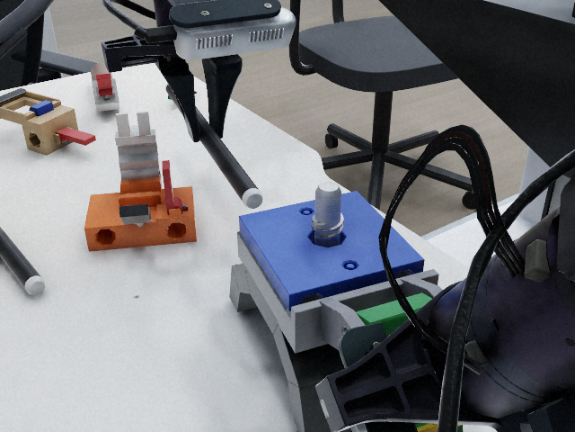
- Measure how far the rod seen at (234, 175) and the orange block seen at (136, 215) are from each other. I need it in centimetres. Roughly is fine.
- approx. 9 centimeters
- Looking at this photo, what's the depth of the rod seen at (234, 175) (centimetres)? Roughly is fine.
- approx. 50 centimeters
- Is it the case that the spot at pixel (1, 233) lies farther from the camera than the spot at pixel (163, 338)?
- yes
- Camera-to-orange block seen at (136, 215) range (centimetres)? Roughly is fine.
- approx. 52 centimeters
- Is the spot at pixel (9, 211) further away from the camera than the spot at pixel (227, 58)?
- yes
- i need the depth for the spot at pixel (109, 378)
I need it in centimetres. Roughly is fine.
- approx. 44 centimeters
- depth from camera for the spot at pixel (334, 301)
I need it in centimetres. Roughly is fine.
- approx. 36 centimeters
